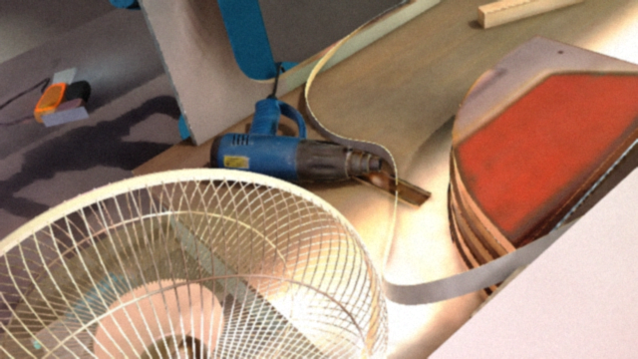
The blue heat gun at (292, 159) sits 98 cm from the camera.
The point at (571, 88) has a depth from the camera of 89 cm.
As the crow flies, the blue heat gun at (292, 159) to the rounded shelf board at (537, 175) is 37 cm.
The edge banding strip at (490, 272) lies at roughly 65 cm from the camera.
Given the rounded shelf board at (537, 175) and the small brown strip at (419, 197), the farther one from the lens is the small brown strip.
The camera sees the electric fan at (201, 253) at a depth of 55 cm.
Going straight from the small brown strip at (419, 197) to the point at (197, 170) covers 50 cm.
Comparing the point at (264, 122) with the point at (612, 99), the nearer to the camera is the point at (612, 99).
